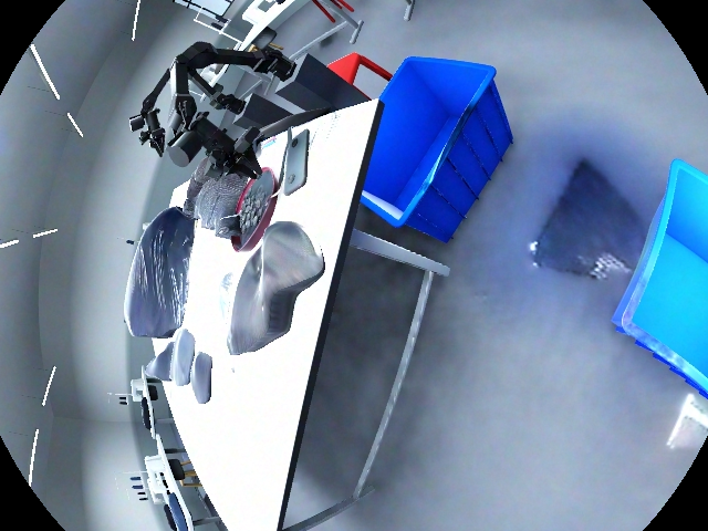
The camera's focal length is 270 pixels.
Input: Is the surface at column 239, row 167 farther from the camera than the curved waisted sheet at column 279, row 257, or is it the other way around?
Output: surface at column 239, row 167
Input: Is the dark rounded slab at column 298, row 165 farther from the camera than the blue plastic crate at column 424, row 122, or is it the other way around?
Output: blue plastic crate
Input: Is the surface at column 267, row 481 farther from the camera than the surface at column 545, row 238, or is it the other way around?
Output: surface at column 545, row 238
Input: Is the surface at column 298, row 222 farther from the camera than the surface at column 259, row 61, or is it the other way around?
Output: surface at column 259, row 61
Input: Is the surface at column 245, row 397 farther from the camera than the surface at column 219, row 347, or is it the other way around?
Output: surface at column 219, row 347
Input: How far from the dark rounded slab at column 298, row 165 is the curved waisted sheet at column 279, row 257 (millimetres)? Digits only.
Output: 231
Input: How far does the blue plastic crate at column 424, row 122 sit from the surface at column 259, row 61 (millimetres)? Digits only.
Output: 768
